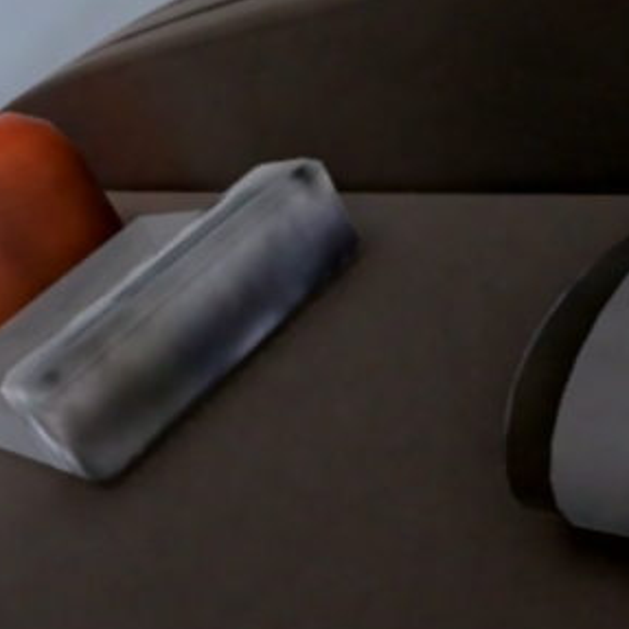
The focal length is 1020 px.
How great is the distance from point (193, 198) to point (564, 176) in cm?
8.8

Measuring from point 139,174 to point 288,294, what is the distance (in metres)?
0.094

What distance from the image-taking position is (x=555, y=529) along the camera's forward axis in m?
0.073

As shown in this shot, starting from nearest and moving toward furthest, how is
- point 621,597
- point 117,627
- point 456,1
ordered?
1. point 621,597
2. point 117,627
3. point 456,1

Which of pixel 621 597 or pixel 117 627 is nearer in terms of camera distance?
pixel 621 597

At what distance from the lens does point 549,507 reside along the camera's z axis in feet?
0.213

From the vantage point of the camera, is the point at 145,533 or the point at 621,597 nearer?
the point at 621,597

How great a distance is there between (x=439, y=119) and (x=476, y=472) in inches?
2.21

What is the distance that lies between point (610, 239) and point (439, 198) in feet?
0.107

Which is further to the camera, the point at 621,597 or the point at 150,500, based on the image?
the point at 150,500

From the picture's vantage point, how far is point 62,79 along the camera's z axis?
8.18 inches

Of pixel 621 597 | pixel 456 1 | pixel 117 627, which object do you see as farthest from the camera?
pixel 456 1

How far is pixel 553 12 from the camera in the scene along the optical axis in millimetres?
103

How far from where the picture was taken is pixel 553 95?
0.361 ft

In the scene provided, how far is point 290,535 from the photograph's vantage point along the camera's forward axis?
86mm

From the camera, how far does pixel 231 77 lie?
156mm

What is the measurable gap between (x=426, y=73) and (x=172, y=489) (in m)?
0.058

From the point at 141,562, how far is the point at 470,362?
0.036 meters

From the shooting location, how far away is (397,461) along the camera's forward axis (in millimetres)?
89

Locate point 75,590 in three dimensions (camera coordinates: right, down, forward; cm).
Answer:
(-2.3, 2.6, 9.4)

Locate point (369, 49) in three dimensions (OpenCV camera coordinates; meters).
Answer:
(0.007, -0.033, 0.127)

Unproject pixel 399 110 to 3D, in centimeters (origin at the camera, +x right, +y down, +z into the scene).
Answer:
(1.0, -2.6, 13.0)

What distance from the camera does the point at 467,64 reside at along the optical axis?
11.6 centimetres
